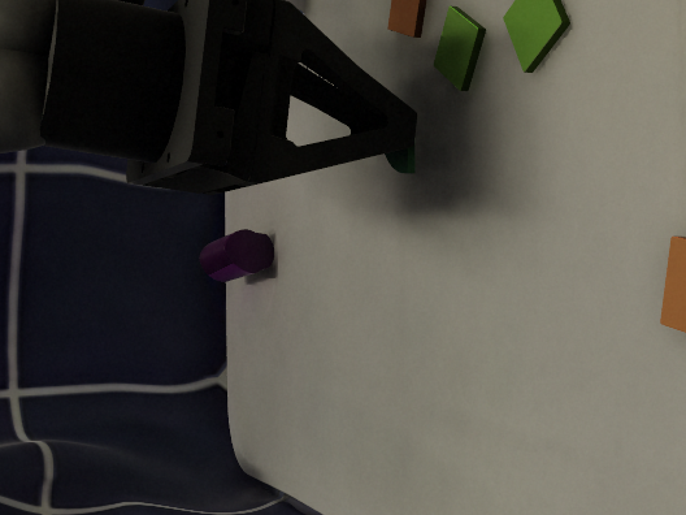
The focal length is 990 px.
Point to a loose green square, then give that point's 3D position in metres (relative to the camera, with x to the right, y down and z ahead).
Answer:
(532, 17), at (0.066, -0.084, 0.351)

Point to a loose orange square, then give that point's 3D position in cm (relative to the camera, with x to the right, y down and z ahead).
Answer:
(409, 17), at (2.9, -10.4, 43.2)

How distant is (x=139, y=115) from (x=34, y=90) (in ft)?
0.120

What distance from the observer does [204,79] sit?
12.94 inches

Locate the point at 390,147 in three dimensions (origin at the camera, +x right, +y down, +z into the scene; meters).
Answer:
(0.019, -0.044, 0.395)

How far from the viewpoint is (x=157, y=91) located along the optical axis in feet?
1.135

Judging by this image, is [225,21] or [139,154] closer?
[225,21]

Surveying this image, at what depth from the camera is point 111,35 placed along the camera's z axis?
0.340 metres

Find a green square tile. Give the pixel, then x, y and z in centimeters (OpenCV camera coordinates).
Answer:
[457, 31], at (4.5, -8.9, 39.6)

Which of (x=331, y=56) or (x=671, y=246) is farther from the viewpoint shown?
(x=331, y=56)

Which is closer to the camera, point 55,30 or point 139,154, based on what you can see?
point 55,30

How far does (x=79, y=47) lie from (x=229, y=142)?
0.061m

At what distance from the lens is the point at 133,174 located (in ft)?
1.333

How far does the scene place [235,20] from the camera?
33.3 centimetres

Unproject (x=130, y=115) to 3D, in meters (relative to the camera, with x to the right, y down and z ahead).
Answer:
(-0.075, -0.050, 0.346)

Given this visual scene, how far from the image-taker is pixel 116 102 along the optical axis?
342 mm

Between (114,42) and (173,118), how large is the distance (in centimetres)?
3.3

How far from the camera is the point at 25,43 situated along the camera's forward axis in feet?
1.105

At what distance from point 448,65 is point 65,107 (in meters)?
0.154

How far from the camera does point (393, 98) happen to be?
0.396m

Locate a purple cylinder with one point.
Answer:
(217, 262)
